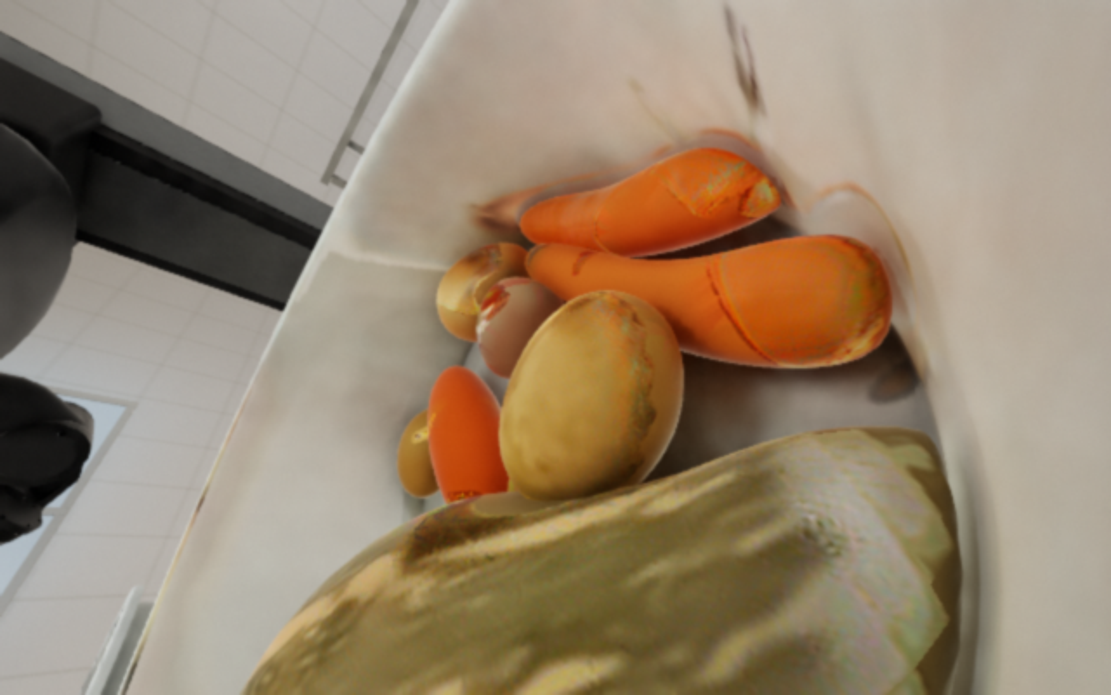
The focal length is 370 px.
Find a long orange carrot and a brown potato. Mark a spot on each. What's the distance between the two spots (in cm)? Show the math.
Long orange carrot: at (599, 219), depth ≈ 13.1 cm
Brown potato: at (577, 433), depth ≈ 7.2 cm
Difference across the image ≈ 6.2 cm
Depth difference = 13.1 − 7.2 = 5.9 cm
Straight-line distance = √(difference across the image² + depth difference²) = √(6.2² + 5.9²) = 8.6 cm
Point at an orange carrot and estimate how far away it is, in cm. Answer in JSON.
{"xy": [769, 310], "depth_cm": 7.3}
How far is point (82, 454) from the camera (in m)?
0.459
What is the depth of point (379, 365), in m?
0.201
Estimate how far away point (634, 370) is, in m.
0.076
